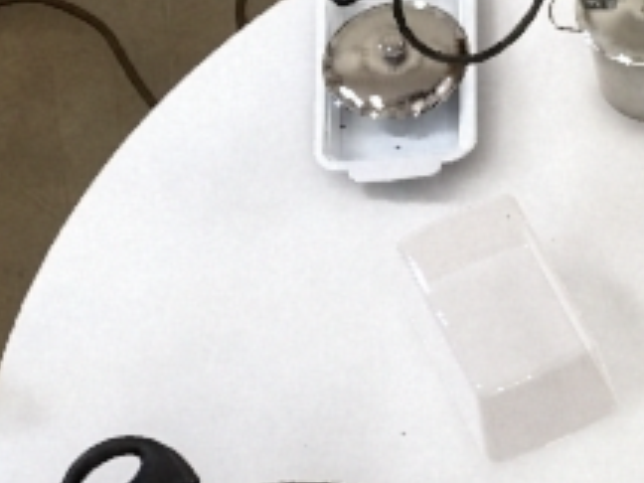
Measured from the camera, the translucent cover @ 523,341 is 9.0 ft away.
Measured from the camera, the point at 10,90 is 13.1 ft away.
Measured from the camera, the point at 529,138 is 9.6 ft away.
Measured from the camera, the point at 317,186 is 9.6 ft away.
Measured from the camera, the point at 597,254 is 9.4 ft away.
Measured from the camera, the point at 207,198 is 9.7 ft away.
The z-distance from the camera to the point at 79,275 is 9.6 ft.
